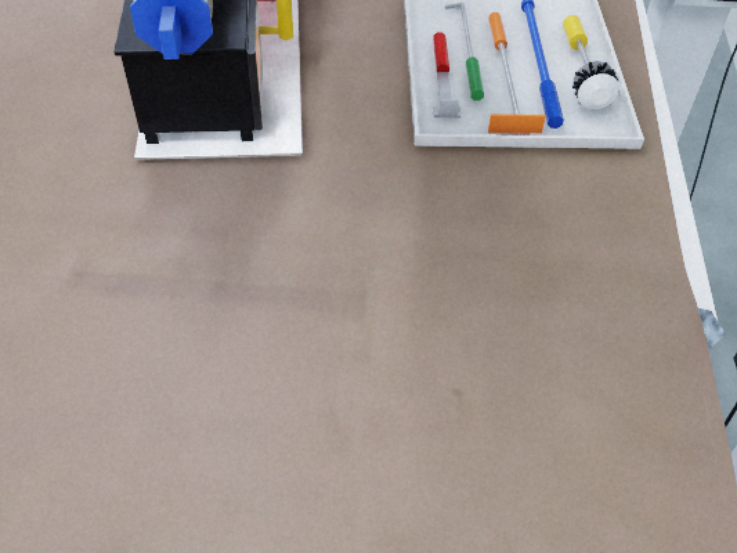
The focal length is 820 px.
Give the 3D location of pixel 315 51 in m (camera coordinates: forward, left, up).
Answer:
(0.923, 0.059, 0.253)

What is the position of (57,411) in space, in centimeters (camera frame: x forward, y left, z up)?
(62.9, 23.7, -10.3)

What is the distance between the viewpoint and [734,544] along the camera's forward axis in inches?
22.56

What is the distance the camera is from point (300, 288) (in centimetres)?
70.5

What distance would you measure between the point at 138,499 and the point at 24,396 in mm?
131

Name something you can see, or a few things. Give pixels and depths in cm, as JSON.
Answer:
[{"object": "hook", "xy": [472, 76], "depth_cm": 87.1}, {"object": "brush", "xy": [599, 94], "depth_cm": 83.6}, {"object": "rake", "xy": [506, 119], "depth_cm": 82.3}, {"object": "long blue rod", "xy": [551, 97], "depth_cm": 85.0}]

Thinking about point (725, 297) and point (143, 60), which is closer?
point (143, 60)

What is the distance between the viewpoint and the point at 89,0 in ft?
3.193

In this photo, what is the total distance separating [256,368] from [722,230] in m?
1.446

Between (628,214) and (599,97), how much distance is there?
142mm

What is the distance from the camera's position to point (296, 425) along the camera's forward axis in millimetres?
625

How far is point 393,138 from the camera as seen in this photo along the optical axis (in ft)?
2.735

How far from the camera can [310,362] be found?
0.659 m

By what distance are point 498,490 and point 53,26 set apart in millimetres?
717

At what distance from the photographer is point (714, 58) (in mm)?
2195

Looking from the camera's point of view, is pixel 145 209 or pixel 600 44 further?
pixel 600 44

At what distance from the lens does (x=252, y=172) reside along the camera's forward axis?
79.8cm

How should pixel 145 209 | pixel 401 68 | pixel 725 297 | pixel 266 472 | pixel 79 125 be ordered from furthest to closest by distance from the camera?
pixel 725 297
pixel 401 68
pixel 79 125
pixel 145 209
pixel 266 472
